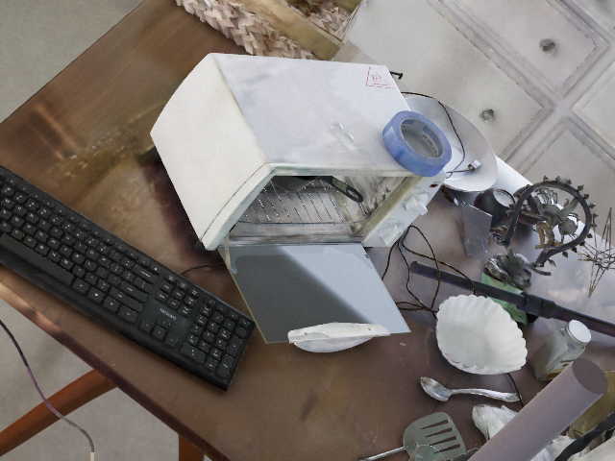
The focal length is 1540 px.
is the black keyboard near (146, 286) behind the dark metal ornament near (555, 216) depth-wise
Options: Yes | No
No

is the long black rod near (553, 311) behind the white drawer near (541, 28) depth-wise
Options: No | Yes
No

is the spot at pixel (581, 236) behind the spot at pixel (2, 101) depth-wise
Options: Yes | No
No

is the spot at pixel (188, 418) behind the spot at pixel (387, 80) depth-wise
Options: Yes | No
No

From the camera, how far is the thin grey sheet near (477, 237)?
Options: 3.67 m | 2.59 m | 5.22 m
2.59 m

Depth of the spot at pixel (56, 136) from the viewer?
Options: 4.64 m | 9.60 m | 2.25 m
2.25 m

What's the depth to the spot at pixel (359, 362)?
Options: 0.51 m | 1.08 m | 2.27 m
2.27 m

